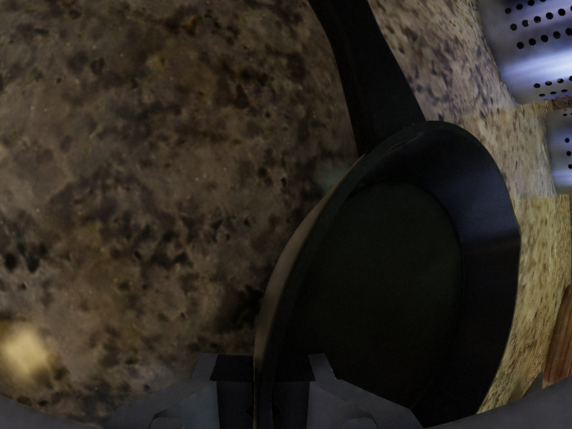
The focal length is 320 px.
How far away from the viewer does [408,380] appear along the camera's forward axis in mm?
133

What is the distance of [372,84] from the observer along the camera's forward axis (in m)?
0.08

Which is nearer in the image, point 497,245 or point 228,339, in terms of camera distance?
point 228,339

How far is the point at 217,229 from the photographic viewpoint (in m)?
0.09

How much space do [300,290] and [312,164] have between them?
0.04 metres

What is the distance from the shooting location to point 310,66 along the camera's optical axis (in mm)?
108

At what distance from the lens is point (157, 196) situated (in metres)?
0.08

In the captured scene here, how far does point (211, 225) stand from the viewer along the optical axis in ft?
0.30

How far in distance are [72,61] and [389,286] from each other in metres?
0.14

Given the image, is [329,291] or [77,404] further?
[329,291]

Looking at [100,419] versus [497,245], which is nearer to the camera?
[100,419]

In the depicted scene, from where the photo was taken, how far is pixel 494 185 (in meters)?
0.12

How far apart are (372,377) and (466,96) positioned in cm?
17.2

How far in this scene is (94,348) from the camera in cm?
7.2

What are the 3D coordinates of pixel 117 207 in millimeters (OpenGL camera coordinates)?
(-45, 2, -76)

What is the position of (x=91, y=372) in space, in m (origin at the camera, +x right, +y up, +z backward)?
(-0.055, -0.046, -0.071)
